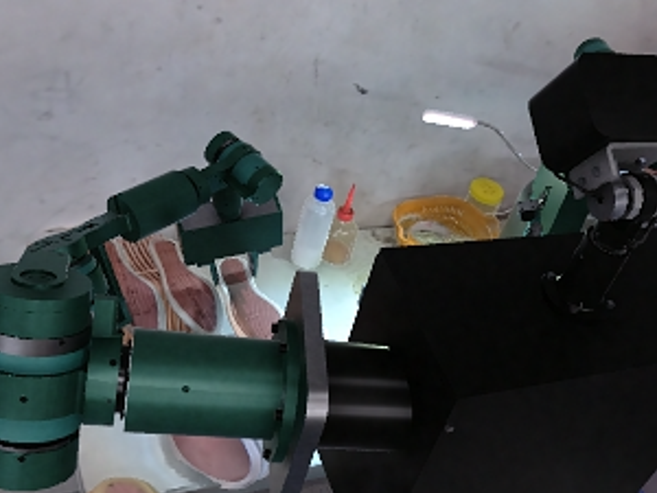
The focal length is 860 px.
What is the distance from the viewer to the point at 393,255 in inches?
28.40

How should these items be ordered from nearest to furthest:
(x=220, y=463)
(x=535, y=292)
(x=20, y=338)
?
(x=20, y=338), (x=535, y=292), (x=220, y=463)

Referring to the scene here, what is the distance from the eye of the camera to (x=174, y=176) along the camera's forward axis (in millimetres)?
1082

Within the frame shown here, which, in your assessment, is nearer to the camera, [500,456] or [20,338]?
[20,338]

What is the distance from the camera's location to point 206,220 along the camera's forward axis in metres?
1.280

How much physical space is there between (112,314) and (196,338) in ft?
0.209

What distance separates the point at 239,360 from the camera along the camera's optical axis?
2.211 ft

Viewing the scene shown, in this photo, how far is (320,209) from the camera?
1.577 meters

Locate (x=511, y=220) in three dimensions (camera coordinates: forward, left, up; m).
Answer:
(1.482, -0.317, 0.046)

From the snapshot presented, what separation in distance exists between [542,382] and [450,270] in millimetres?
128

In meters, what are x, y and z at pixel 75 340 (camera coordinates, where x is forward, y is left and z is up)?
(0.646, 0.180, -0.069)

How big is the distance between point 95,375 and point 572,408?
376mm

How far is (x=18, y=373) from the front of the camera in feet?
2.085

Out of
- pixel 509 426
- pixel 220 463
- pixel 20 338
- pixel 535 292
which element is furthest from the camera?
pixel 220 463

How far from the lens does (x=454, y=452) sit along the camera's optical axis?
677 millimetres

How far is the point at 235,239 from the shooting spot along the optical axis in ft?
4.323

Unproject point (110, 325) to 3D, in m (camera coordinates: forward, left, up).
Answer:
(0.667, 0.161, -0.060)

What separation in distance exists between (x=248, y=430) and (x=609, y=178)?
1.107ft

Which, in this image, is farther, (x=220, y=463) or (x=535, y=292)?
(x=220, y=463)

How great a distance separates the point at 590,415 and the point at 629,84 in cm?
27.7

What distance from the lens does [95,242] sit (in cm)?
101.0

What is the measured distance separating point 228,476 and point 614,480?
24.50 inches

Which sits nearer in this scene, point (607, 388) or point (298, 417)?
point (298, 417)
